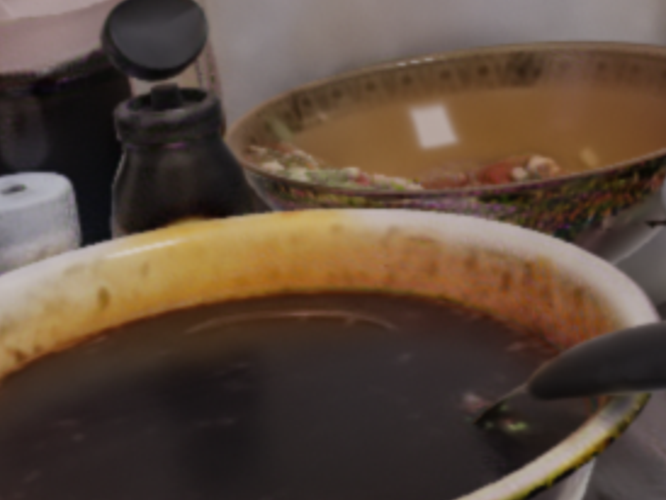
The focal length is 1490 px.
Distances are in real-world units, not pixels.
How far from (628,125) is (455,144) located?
0.08 metres

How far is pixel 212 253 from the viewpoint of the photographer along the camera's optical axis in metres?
0.51

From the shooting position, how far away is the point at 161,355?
0.47 meters

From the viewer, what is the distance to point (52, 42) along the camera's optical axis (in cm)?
56.0

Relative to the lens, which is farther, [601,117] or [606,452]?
[601,117]

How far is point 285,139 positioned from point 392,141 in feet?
0.19

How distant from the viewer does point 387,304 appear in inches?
19.40

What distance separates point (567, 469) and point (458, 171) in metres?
0.36

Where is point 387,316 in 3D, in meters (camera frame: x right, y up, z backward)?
(0.018, -0.021, -0.483)

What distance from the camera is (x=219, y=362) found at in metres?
0.46

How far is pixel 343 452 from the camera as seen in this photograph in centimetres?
40.0

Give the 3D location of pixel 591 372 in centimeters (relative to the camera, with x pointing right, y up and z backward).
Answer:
(5.9, -2.8, -34.6)

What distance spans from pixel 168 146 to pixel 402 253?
0.295ft

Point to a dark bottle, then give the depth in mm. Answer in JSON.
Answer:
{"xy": [156, 192], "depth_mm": 517}

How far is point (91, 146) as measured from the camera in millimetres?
582

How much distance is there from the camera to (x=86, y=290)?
498 millimetres

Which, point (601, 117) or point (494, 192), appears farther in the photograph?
point (601, 117)
